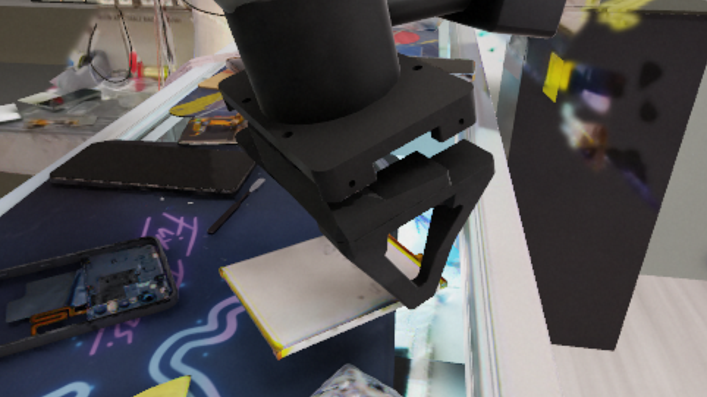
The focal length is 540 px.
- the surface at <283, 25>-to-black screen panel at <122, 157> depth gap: 0.30 m
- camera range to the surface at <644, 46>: 1.30 m
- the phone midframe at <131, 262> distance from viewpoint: 0.35 m
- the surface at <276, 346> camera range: 0.22 m
